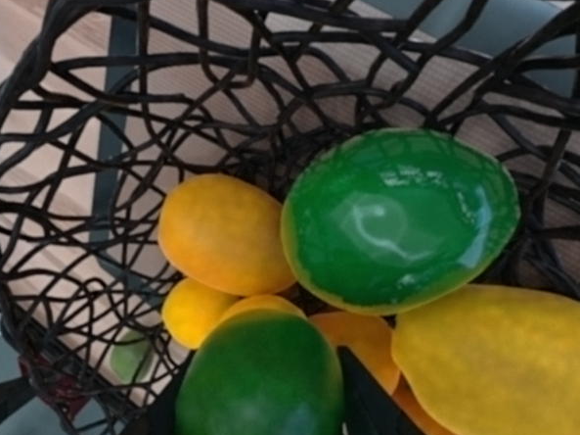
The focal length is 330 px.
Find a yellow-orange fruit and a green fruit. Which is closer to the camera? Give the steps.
Yellow-orange fruit: at (246, 252), depth ≈ 15.2 cm
Green fruit: at (446, 191), depth ≈ 9.8 cm
Depths: 9.8 < 15.2
Closer to the camera: green fruit
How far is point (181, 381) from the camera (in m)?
0.108
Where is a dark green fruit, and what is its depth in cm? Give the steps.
Location: (279, 389)
Edge pixels: (175, 408), (344, 408)
Span in the image = 344 - 175 = 169 px
Real span ≈ 4.8 cm
Distance from the camera = focal length × real span / span in the image = 330 × 4.8 / 169 = 9.4 cm
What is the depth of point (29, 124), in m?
0.281
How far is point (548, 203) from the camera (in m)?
0.143
